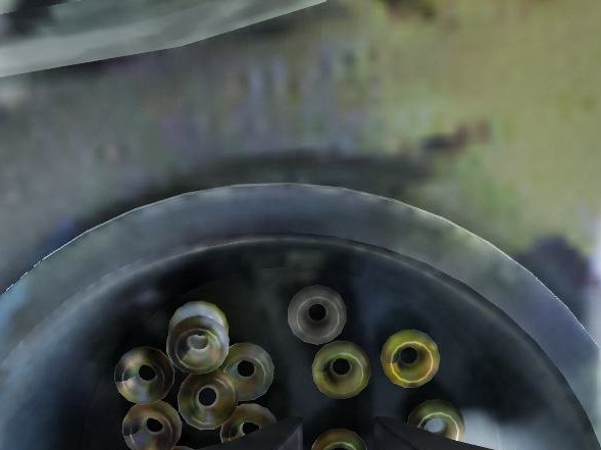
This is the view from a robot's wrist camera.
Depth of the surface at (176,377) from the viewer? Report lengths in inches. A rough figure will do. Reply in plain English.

The estimated depth of the surface at (176,377) from the camera is 4 in.

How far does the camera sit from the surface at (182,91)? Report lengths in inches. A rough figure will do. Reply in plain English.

In this image, the depth of the surface at (182,91) is roughly 3 in.

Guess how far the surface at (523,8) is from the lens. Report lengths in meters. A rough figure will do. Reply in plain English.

The camera is separated from the surface at (523,8) by 0.07 m.

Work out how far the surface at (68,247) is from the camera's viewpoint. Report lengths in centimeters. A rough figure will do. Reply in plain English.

The depth of the surface at (68,247) is 8 cm.

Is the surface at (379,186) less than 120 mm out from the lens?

Yes

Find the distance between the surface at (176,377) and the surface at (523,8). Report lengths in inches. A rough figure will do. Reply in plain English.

The vector from the surface at (176,377) to the surface at (523,8) has a length of 4 in.

